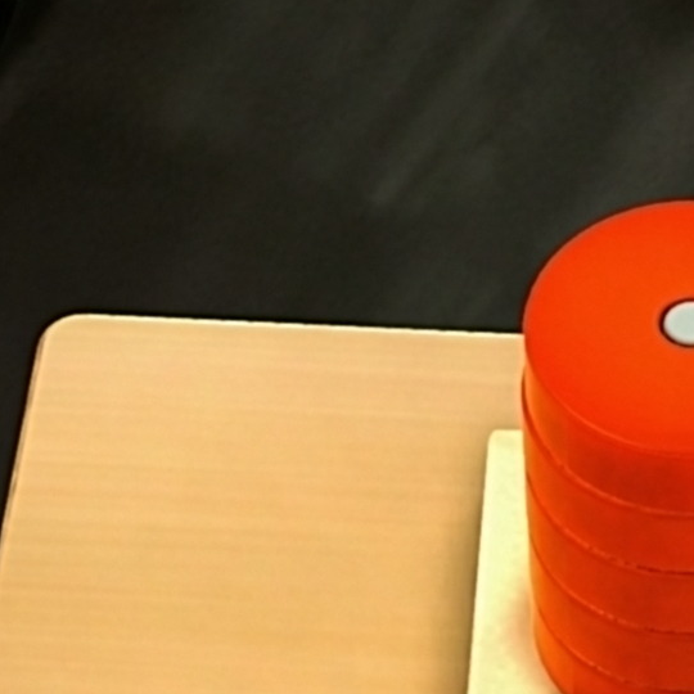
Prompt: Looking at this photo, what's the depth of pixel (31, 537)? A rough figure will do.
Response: around 62 cm

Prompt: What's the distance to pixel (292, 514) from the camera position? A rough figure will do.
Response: around 62 cm

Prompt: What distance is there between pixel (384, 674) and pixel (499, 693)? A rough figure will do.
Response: around 2 cm

